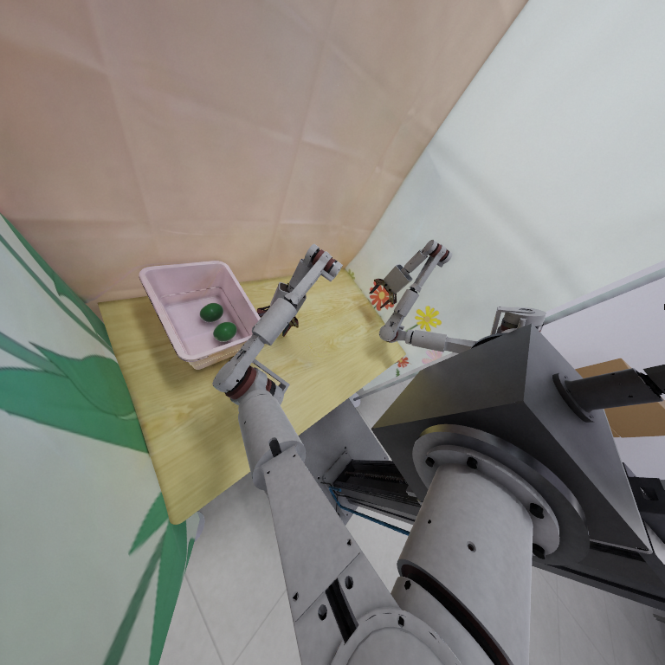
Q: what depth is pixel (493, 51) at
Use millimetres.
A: 530 millimetres or so.
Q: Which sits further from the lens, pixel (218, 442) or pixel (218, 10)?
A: Pixel (218, 442) sits farther back.
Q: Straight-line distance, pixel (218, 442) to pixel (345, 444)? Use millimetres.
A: It's about 682 millimetres.
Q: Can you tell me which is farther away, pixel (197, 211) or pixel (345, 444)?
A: That would be pixel (345, 444).
